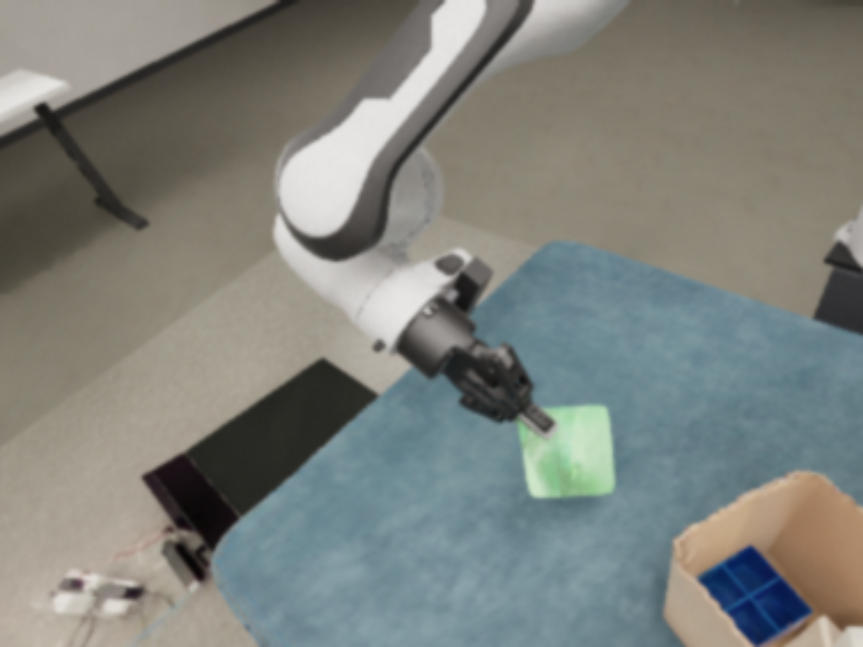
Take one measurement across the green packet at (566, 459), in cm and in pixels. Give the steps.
Actual size ≈ 8.8 cm
Edge pixels: (562, 406), (569, 495)
Size in pixels = √((569 - 562)² + (495 - 406)²) = 89 px
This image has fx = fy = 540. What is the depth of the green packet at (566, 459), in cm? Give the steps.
Distance = focal length × actual size / size in pixels = 540 × 8.8 / 89 = 53.4 cm
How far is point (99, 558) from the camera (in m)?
1.593
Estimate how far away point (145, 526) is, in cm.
163.6
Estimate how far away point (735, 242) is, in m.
1.922
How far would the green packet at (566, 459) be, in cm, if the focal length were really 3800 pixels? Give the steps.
Distance = focal length × actual size / size in pixels = 3800 × 8.8 / 89 = 375.7 cm
